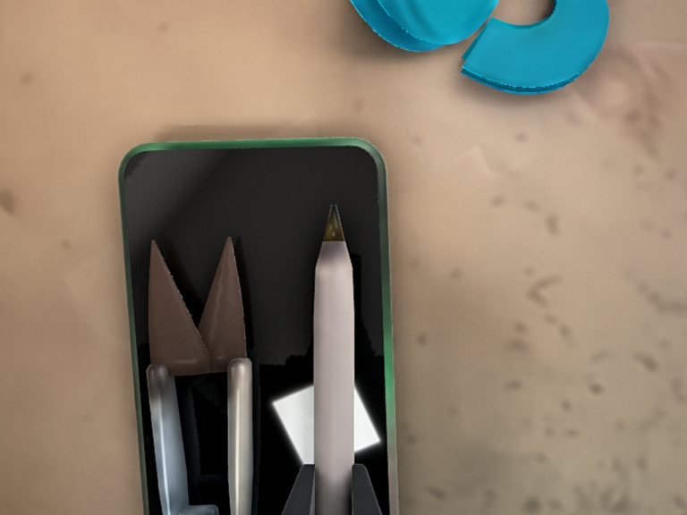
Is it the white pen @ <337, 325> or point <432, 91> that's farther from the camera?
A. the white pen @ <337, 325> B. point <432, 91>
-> B. point <432, 91>
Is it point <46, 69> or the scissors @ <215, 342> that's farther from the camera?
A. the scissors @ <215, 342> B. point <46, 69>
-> B. point <46, 69>
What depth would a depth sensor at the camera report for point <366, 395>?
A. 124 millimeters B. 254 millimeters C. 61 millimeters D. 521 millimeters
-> A. 124 millimeters
